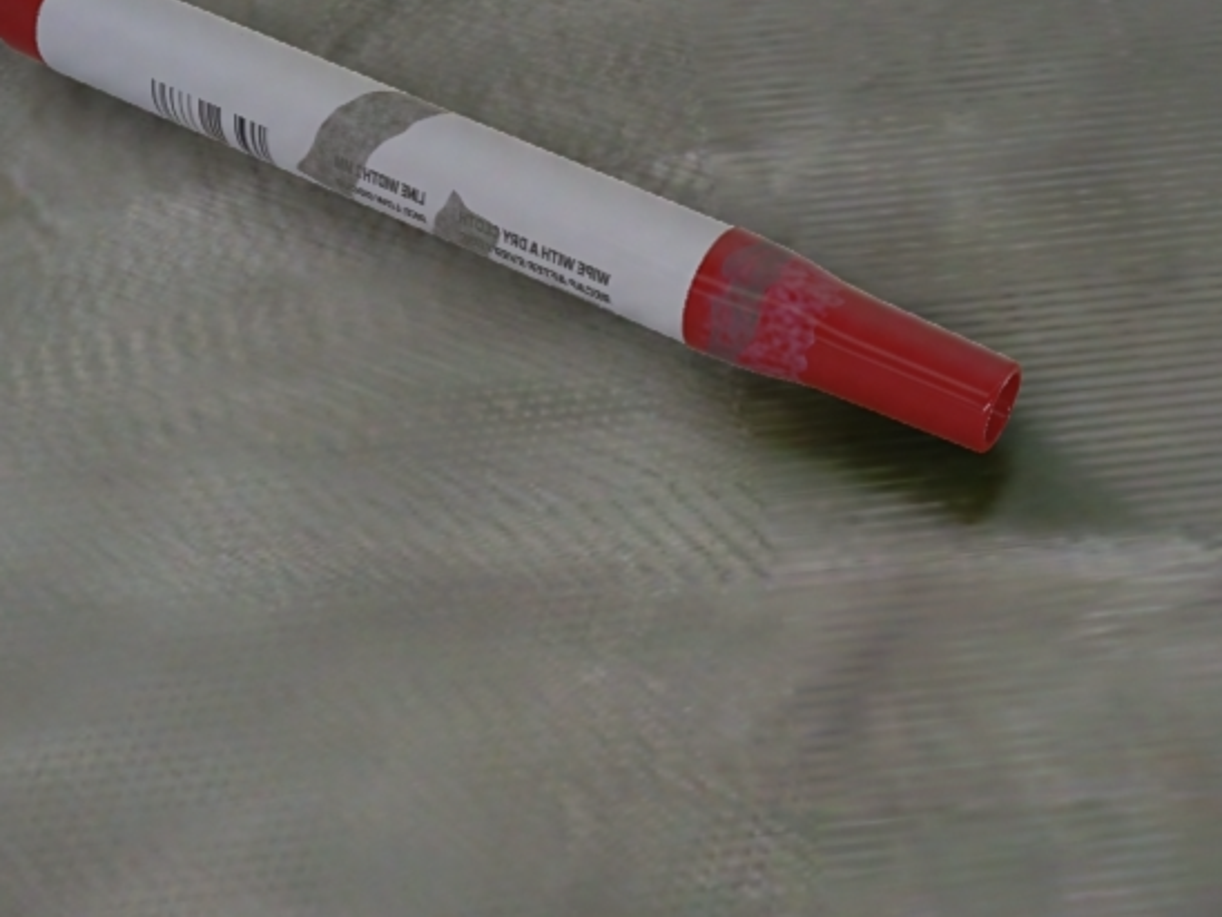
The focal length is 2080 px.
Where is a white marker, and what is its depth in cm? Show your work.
Pixel: (141, 30)
Endpoints: (331, 189), (376, 82)
Size in the image = sqrt((376 - 331)^2 + (189 - 82)^2) = 116 px
True size ≈ 1.3 cm
Depth = focal length * true size / size in the image = 2080 * 1.3 / 116 = 23.3 cm
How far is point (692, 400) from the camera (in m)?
0.225
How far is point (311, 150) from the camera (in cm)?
23.7
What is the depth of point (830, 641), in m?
0.205
